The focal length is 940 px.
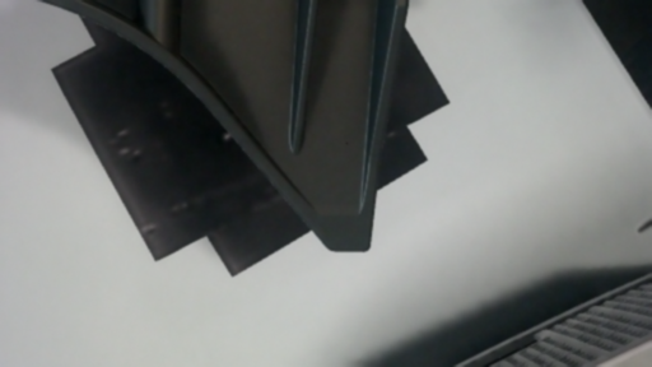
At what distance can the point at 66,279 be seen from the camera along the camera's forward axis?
1.316 feet

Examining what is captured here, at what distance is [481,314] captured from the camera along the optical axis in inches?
15.43

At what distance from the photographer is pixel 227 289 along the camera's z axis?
0.398m

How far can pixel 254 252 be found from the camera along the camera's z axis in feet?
1.311

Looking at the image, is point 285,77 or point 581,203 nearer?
point 285,77

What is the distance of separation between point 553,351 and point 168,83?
20.2cm

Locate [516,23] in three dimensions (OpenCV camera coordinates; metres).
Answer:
(0.084, -0.070, 0.412)

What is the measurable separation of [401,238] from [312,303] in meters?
0.047

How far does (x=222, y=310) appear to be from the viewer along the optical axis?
1.301ft

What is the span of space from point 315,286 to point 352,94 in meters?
0.156

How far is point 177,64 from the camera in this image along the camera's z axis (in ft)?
0.774

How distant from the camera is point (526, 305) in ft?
1.286

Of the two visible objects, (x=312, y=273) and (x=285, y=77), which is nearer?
(x=285, y=77)

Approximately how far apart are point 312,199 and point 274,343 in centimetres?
14.6

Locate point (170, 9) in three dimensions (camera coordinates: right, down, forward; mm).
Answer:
(-39, -43, 232)

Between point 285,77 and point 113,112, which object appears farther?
point 113,112

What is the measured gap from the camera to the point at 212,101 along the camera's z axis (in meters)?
0.243

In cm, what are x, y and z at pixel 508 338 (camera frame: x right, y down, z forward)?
(7.6, 6.5, 39.0)

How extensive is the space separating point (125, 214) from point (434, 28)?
6.22 inches

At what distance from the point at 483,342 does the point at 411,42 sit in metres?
0.133

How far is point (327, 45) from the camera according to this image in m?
0.252
